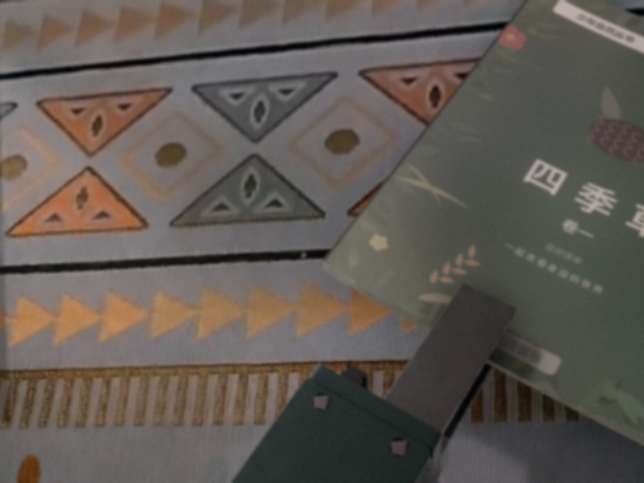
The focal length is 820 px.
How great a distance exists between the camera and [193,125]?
486 millimetres

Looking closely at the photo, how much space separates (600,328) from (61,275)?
0.963 ft

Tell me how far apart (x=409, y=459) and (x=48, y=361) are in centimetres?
27.9

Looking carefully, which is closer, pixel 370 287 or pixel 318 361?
pixel 370 287

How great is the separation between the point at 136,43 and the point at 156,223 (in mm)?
127

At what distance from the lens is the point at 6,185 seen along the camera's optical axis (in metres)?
0.50

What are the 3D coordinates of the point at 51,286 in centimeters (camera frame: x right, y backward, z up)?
(-15.2, -46.6, -2.5)

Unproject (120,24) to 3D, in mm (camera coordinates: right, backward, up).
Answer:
(-129, -526, 138)

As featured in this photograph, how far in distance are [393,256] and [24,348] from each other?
0.736 ft

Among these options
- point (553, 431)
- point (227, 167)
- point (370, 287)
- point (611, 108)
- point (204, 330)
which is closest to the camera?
point (370, 287)

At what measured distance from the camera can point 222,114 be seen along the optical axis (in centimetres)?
48.4

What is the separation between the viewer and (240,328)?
43.2cm

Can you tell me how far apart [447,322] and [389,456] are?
0.330ft

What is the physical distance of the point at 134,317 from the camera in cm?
44.8

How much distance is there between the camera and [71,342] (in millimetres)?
450

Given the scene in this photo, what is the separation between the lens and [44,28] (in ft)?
1.76

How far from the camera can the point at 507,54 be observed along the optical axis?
42.4 centimetres

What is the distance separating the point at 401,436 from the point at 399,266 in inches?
5.08

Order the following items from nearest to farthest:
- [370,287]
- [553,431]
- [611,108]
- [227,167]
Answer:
[370,287] → [553,431] → [611,108] → [227,167]

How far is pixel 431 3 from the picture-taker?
0.48 metres

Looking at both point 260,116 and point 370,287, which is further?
point 260,116

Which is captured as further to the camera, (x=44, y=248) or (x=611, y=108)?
(x=44, y=248)

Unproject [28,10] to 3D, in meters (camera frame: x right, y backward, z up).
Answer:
(-0.194, -0.547, 0.153)
